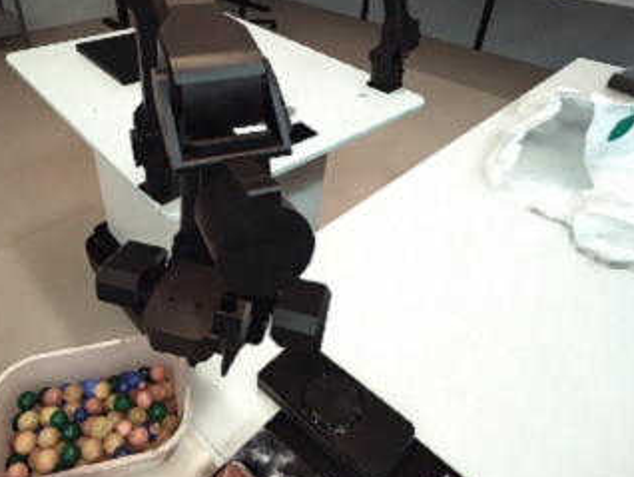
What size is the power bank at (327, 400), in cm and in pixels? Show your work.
Real span ≈ 14.1 cm
Opposite edges: (277, 355), (396, 462)
Span in pixels = √((396 - 277)² + (462 - 355)²) = 160 px
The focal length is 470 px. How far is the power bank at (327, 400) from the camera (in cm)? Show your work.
Depth = focal length · real span / span in pixels = 470 · 14.1 / 160 = 41.4 cm
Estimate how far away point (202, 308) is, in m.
0.315
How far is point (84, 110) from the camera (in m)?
0.973
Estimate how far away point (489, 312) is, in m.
0.565
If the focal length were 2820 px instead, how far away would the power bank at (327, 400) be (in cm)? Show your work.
Depth = focal length · real span / span in pixels = 2820 · 14.1 / 160 = 248.5 cm
